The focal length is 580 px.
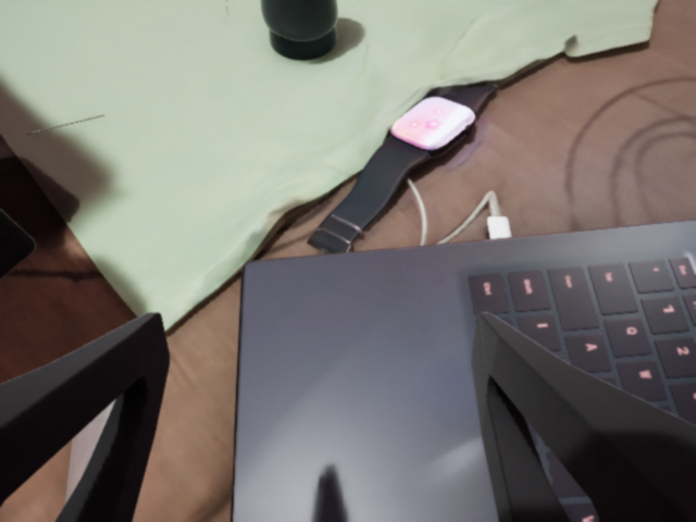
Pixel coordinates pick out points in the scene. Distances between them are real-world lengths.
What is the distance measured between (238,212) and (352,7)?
19.3 cm

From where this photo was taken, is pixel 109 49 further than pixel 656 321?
Yes

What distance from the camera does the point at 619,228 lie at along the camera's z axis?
266 millimetres

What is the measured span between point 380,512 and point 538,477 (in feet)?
0.409

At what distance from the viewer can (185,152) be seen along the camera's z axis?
13.59 inches

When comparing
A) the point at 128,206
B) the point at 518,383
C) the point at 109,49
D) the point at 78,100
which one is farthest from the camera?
the point at 109,49

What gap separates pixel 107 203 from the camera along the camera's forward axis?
326mm

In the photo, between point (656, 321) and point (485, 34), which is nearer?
point (656, 321)

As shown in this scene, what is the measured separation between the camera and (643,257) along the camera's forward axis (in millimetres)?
258

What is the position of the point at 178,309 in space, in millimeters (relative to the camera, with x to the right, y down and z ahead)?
(-85, 24, 289)

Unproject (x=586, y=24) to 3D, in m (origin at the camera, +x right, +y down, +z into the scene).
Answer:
(0.148, -0.147, 0.359)

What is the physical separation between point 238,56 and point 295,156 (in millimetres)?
103

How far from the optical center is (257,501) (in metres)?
0.224

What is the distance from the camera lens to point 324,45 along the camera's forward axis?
14.94 inches

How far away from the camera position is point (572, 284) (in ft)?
0.835

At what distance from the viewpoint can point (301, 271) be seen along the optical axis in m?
0.273

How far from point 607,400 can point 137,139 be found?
32.9 centimetres

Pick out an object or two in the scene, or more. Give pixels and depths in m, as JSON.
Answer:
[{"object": "white charging cable", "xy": [497, 223], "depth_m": 0.280}, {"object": "smartwatch", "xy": [461, 110], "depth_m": 0.330}]
